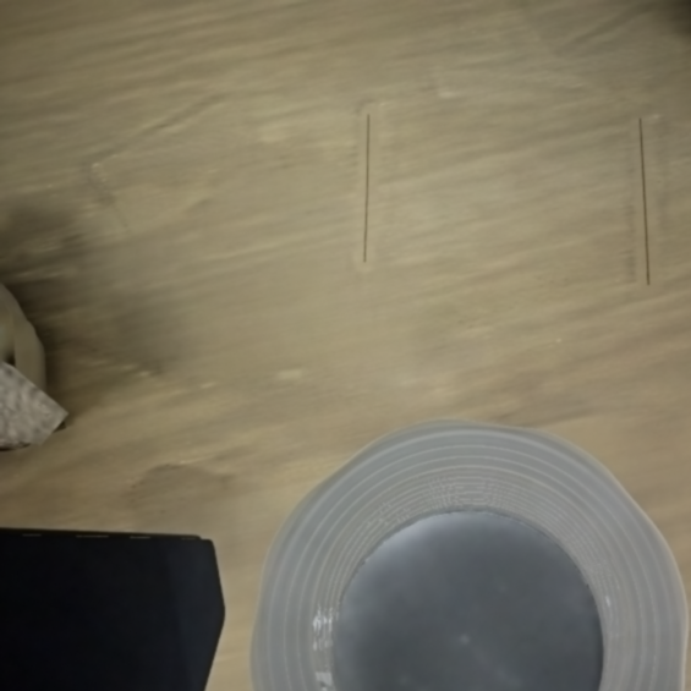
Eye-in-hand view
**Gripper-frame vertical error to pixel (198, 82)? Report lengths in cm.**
It's 1.4 centimetres down.

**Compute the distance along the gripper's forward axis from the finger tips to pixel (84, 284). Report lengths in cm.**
I'd say 19.4 centimetres.

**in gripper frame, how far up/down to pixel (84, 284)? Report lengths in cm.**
Go 6.3 centimetres down.

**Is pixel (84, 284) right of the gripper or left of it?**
Left, judging by the image.

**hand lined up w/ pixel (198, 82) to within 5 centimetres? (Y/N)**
N

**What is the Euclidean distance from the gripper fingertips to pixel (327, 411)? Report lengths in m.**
The fingertips are 0.193 metres from pixel (327, 411).

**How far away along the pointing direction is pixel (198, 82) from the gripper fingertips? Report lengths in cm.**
Around 24.3 centimetres to go.

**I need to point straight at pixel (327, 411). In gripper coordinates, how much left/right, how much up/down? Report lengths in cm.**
Move the gripper 4.2 centimetres left and 9.1 centimetres down.

